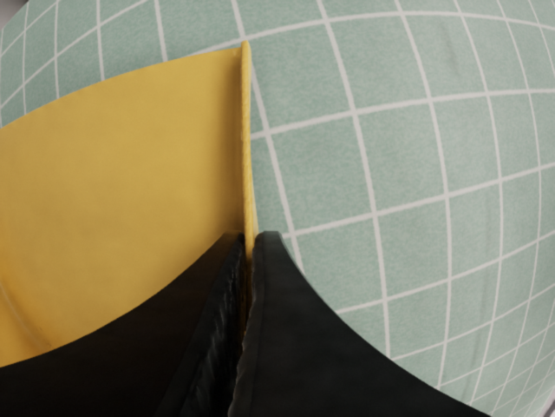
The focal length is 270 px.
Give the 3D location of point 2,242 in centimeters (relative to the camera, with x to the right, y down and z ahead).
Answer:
(-15.8, 2.0, 9.5)

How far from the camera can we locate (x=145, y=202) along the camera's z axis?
85 mm

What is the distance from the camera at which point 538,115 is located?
100 millimetres

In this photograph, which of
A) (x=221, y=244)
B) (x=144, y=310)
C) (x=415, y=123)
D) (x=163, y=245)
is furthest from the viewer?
(x=415, y=123)

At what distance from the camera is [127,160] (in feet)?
0.270

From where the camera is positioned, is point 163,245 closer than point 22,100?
Yes

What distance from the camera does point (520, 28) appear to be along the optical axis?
3.52 inches

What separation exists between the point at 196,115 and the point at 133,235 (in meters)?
0.048

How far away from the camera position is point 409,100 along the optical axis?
4.20 inches

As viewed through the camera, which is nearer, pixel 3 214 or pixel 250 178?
pixel 250 178

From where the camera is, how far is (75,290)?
94mm

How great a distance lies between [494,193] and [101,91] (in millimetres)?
192

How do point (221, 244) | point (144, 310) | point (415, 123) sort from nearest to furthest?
point (144, 310) < point (221, 244) < point (415, 123)

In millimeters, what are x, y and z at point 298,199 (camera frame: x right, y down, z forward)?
(10, -4, 120)

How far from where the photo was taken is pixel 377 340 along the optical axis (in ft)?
0.439

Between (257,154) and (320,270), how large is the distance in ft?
0.204

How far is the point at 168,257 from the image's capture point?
88mm

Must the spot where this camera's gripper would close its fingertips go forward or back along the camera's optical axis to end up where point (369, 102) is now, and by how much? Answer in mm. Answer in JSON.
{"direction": "forward", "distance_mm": 31}

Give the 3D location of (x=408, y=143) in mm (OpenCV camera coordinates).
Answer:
(60, -30, 111)

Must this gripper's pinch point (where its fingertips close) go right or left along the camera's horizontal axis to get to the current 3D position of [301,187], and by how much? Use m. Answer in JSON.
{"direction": "right", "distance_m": 0.018}

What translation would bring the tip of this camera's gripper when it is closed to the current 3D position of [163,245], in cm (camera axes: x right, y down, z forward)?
(-3.3, -0.1, 0.9)

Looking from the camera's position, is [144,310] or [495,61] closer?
[144,310]

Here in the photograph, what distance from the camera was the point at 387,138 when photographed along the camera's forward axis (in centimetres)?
11.1

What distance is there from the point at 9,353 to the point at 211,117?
0.174 meters

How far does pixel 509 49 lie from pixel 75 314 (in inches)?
10.76

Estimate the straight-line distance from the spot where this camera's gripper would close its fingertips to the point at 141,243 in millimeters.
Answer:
43
